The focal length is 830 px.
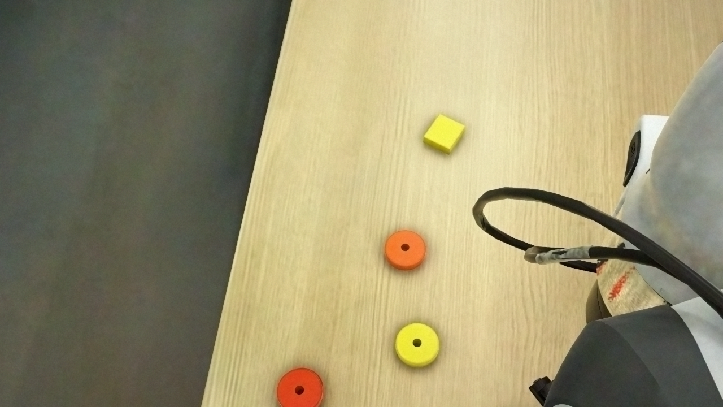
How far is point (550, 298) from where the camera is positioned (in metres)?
0.726

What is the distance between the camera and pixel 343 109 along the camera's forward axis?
2.744 ft

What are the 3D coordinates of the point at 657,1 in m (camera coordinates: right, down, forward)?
(0.319, -0.218, 0.899)

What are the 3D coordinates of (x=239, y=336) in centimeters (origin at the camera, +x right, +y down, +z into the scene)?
(-10.5, 11.4, 71.6)

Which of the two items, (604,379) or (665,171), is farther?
(665,171)

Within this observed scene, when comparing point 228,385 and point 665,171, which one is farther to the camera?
point 228,385

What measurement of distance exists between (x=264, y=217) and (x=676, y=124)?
0.508 metres

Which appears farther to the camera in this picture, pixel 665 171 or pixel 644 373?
pixel 665 171

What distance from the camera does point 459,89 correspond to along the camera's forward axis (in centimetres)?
84.6

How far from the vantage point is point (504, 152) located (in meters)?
0.805

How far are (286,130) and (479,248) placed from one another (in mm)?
225

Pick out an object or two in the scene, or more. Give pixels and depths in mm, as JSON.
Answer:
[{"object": "red disc", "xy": [286, 395], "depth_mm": 666}, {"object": "orange disc", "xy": [404, 261], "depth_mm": 737}, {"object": "yellow block", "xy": [440, 132], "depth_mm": 805}, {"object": "yellow disc", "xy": [419, 355], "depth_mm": 692}]

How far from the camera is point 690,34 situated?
0.875 meters

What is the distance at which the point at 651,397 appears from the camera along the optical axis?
0.776ft

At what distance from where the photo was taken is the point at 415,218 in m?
0.770

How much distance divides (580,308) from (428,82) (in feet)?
0.916

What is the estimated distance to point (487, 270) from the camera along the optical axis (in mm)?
742

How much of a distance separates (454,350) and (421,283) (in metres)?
0.068
